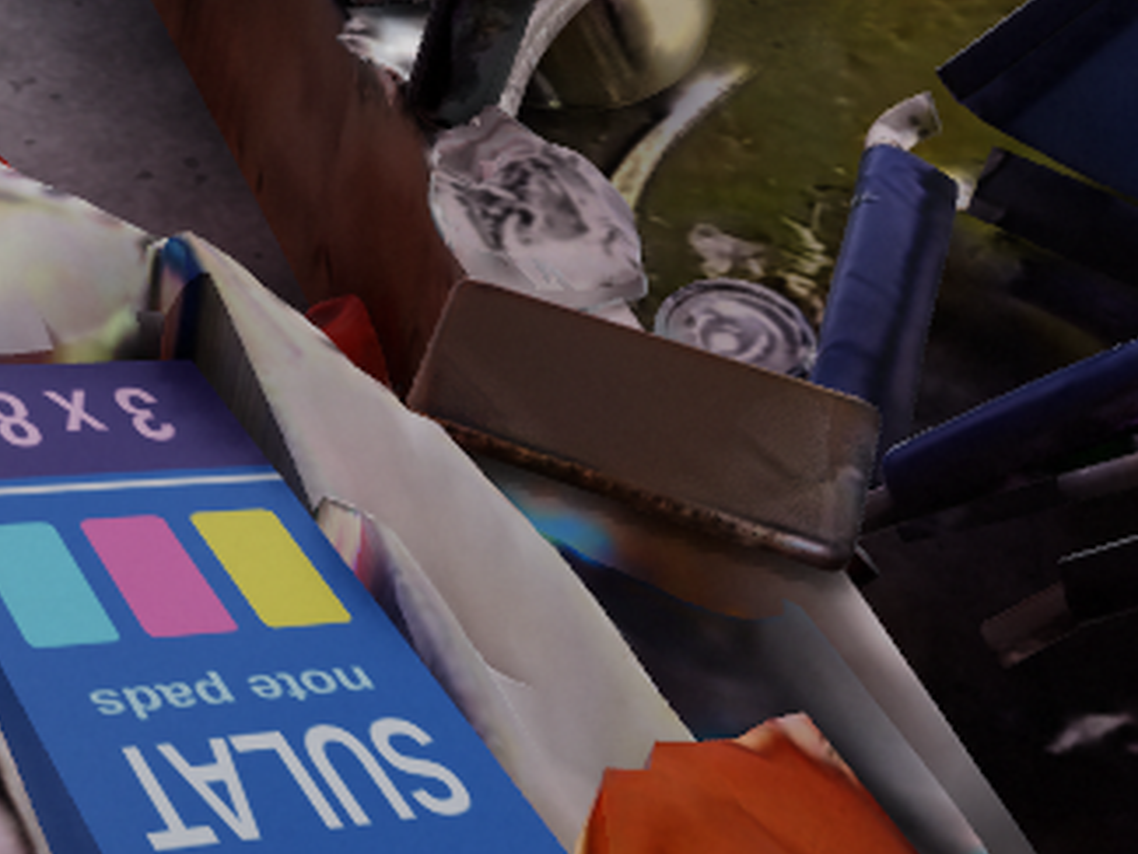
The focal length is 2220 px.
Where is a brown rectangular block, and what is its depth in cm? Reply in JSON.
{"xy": [705, 467], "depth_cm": 77.9}
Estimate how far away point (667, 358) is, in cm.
81.3
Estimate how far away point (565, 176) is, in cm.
129.3
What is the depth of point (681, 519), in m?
0.768
